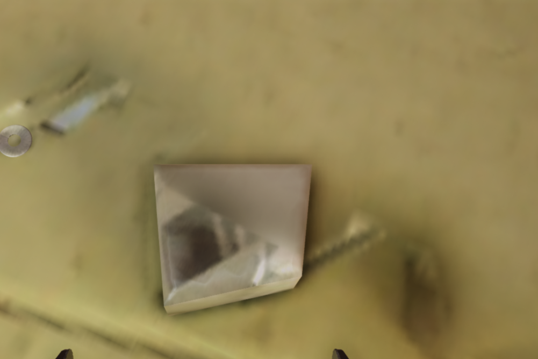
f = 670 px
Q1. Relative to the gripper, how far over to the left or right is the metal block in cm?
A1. Right: 1.0 cm

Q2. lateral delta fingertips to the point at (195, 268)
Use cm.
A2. Left: 0.2 cm

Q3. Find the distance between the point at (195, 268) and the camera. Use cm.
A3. Approximately 16.8 cm

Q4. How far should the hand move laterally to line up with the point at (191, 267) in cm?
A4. Left: 0.3 cm

